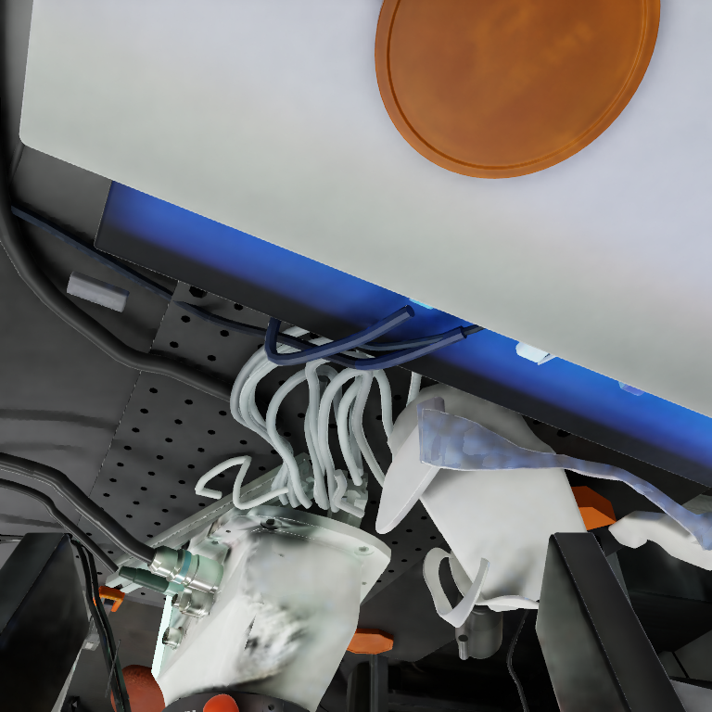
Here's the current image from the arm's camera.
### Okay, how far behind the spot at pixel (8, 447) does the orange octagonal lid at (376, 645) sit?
0.266 m

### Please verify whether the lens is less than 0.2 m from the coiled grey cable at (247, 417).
no

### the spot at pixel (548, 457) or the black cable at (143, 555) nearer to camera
the spot at pixel (548, 457)

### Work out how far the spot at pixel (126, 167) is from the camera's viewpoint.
0.179 m

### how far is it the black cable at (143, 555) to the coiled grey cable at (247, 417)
0.144 m

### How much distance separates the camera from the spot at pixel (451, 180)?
0.179 m

